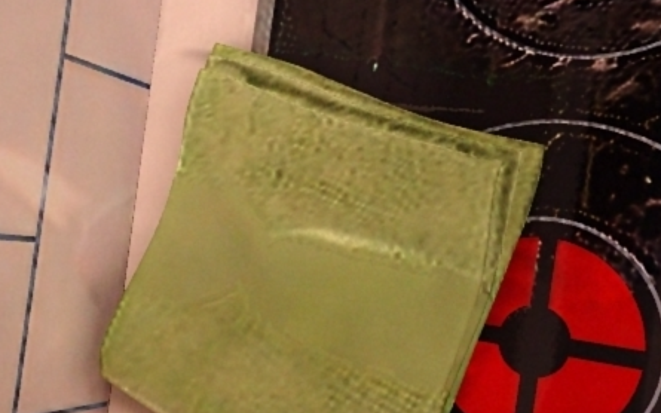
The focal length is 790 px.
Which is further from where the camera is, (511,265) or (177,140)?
(177,140)

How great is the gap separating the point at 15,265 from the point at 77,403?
0.05m

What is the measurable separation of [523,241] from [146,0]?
13.5cm

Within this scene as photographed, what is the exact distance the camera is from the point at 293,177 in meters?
0.21

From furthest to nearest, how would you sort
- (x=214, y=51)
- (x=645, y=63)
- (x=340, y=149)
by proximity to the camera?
1. (x=214, y=51)
2. (x=340, y=149)
3. (x=645, y=63)

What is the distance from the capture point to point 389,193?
19.7 cm

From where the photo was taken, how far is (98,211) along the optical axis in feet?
0.77

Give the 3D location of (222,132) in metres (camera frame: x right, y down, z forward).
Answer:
(-0.030, -0.020, 0.221)

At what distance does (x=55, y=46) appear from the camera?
21.5 cm

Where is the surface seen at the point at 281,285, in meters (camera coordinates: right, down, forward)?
(-0.013, 0.021, 0.207)

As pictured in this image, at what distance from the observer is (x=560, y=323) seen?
182 millimetres

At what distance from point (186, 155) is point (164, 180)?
2.0 cm

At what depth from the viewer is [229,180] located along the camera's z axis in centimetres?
21.9

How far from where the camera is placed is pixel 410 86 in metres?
0.21

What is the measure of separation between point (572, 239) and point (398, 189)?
0.04 m

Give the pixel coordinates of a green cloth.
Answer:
[268, 271]

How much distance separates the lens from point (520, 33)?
19.4 cm

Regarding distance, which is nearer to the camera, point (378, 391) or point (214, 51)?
point (378, 391)
